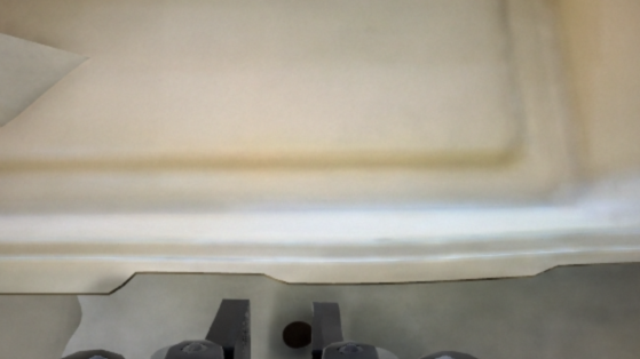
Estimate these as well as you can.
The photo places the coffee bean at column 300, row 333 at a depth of 19.6 cm.
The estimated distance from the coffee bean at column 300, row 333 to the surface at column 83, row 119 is 8.7 cm.
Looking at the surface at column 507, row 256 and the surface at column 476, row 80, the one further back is the surface at column 476, row 80.
